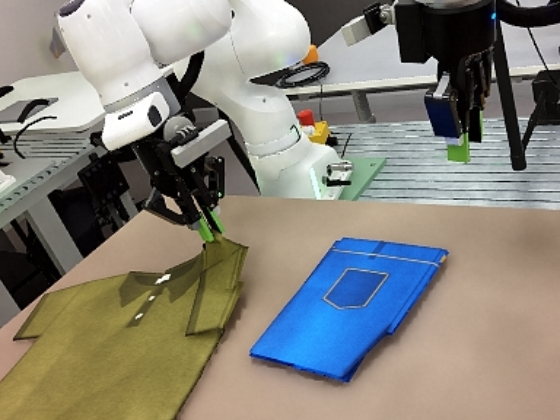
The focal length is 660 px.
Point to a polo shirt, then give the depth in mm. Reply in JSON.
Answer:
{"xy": [80, 334], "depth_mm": 955}

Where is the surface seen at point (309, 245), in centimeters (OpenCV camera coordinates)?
(4.4, 5.2, 96.4)

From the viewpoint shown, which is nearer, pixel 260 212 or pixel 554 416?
pixel 554 416

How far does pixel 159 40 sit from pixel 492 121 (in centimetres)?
84.1

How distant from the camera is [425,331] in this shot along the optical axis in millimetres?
732

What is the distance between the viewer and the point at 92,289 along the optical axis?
41.59 inches

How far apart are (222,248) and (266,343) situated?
7.27 inches

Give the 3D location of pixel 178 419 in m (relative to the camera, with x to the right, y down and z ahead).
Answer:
(-0.114, 0.236, 0.746)

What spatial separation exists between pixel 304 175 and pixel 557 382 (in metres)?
0.732

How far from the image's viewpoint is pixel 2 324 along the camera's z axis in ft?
6.638

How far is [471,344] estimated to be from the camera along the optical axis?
27.22 inches

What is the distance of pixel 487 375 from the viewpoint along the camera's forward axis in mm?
649

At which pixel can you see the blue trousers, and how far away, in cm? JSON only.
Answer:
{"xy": [356, 273], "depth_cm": 83.7}

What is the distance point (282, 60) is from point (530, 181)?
1.641 ft

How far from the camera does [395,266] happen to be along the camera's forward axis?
82.3 centimetres

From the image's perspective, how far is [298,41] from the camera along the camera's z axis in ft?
3.757

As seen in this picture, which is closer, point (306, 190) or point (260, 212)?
point (260, 212)

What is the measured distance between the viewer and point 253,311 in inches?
34.37
